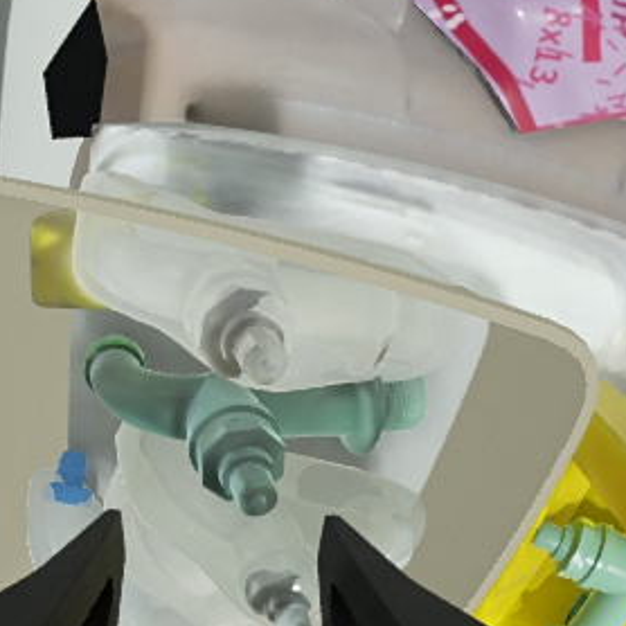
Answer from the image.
The range from the camera to the green tap at column 237, row 424 is 12.4 cm.
Seen from the camera, the spot at column 224, row 300 lies at a depth of 10.9 cm.
Looking through the camera, the spot at column 476, row 343 is about 17.3 cm away.
